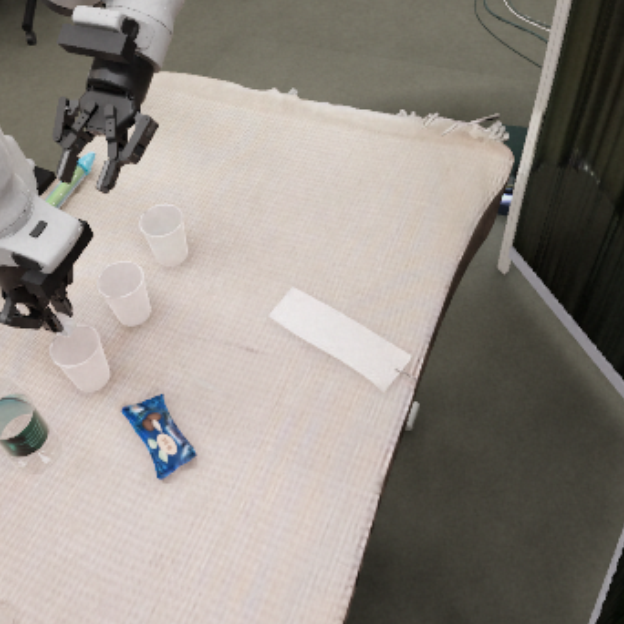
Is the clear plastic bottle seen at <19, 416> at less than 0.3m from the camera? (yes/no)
no

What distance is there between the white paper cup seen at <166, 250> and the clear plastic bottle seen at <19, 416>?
roughly 0.354m

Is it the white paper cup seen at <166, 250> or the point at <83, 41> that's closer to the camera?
the point at <83, 41>

